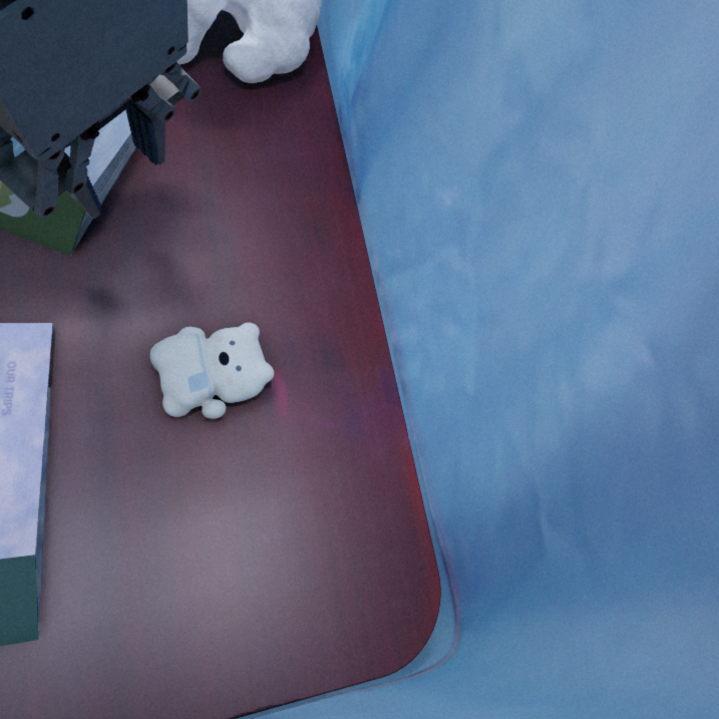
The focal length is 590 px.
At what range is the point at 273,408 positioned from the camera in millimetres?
405

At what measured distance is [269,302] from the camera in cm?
43.2

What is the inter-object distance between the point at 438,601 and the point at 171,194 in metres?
0.35

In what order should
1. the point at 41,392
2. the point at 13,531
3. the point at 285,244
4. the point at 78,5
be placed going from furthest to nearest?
the point at 285,244 > the point at 41,392 > the point at 13,531 > the point at 78,5

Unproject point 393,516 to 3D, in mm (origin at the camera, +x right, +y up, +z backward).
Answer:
(23, -107, -404)

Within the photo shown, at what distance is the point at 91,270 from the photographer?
1.317 ft

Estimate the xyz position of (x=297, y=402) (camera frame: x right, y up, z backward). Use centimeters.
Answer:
(-4.4, -3.0, -41.2)

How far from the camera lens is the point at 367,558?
0.39 meters

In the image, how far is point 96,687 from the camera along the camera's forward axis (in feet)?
1.06

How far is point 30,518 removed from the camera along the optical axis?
0.32 m

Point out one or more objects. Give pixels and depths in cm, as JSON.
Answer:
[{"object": "small white plush bear", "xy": [225, 366], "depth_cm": 37.9}]

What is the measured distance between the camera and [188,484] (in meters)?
0.37

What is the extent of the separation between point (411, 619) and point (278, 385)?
177 mm

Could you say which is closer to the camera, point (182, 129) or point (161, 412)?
point (161, 412)

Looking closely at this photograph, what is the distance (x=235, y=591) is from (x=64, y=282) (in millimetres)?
229

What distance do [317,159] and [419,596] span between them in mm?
348

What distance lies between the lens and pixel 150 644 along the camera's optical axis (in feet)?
1.11

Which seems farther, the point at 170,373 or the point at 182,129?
the point at 182,129
